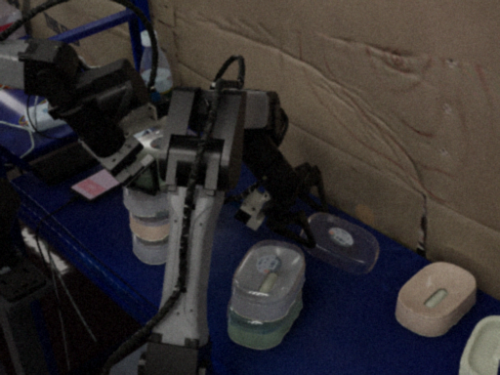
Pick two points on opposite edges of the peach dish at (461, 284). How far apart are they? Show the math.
Actual size ≈ 9.6 cm
Opposite edges: (414, 276), (457, 320)
Size in the image = √((457 − 414)² + (320 − 276)²) = 62 px
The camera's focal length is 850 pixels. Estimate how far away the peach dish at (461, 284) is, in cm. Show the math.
Depth = focal length × actual size ÷ size in the image = 850 × 9.6 ÷ 62 = 131.6 cm
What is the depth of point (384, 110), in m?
1.36
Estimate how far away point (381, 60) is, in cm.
130.9
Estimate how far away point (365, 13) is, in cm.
128.9
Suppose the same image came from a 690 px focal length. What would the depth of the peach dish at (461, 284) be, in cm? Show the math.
Depth = focal length × actual size ÷ size in the image = 690 × 9.6 ÷ 62 = 106.8 cm
